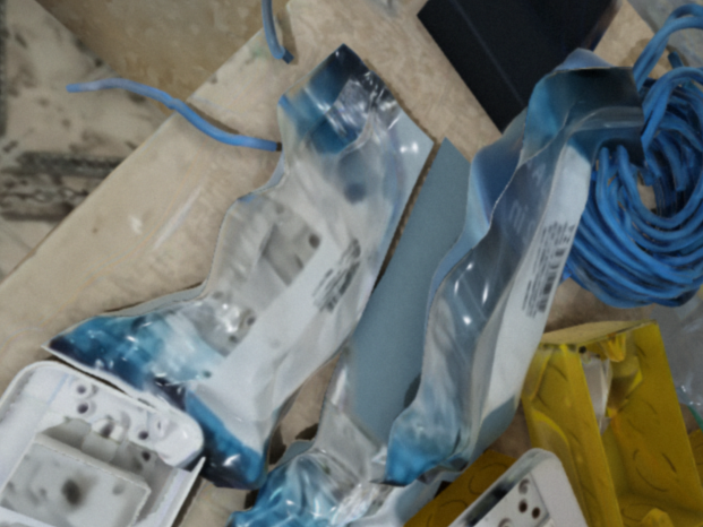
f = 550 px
<question>Can you tell how far the green wire at (702, 424) is from the camera? Report lengths in centimetres. Roughly is fine.</question>
<answer>32 centimeters</answer>
<question>what depth is the plastic packet at (219, 373) at
Report lengths in centimetres. Roughly is fine.</question>
<answer>23 centimeters</answer>
<question>From the camera, how far is the blue wire coil at (661, 276)? Report lengths in centimetres. Roughly is fine.</question>
<answer>30 centimeters</answer>
<question>Is the surface at (590, 267) farther from the camera than the surface at (200, 347)?</question>
<answer>yes</answer>
<question>need distance the surface at (277, 493) to the green wire at (702, 424)
Report lengths in centimetres. Roughly is fine.</question>
<answer>26 centimeters</answer>
<question>Is it the surface at (658, 109) or the surface at (369, 442) that's closer to the camera?</question>
<answer>the surface at (369, 442)</answer>
